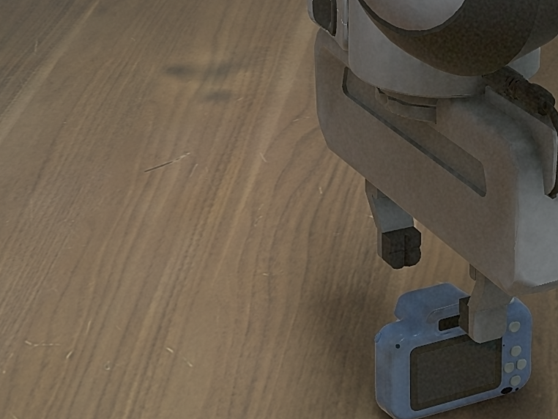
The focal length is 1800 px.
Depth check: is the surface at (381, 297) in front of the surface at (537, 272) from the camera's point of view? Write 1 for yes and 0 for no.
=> 0
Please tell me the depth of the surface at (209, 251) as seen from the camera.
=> Maybe 1.05 meters.
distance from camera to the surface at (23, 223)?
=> That's 1.08 meters.
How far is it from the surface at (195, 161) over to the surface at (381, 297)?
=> Approximately 0.21 meters.
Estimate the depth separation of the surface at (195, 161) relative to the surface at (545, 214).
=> Around 0.39 meters deeper.
